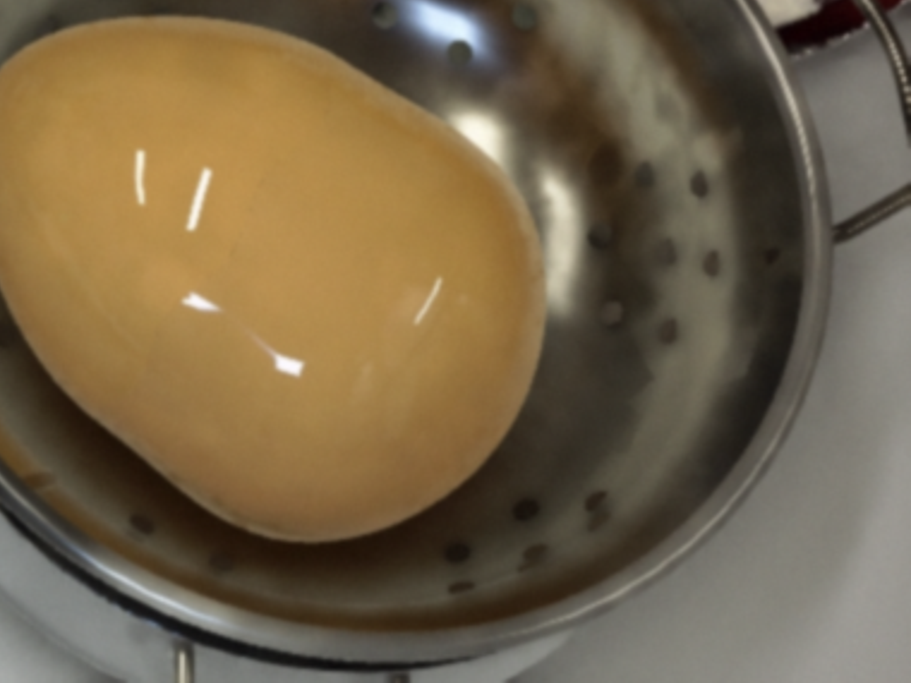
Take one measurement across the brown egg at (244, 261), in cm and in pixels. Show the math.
Actual size ≈ 4.4 cm
Endpoints: (124, 441), (368, 77)
Apparent size = √((368 − 124)² + (441 − 77)²) = 438 px
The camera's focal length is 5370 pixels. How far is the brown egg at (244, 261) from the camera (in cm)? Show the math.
Distance = focal length × actual size ÷ apparent size = 5370 × 4.4 ÷ 438 = 53.9 cm
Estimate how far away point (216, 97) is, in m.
0.528
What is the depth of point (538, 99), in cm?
57.8
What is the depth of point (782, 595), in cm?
57.7
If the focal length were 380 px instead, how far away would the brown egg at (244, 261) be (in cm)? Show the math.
Distance = focal length × actual size ÷ apparent size = 380 × 4.4 ÷ 438 = 3.8 cm
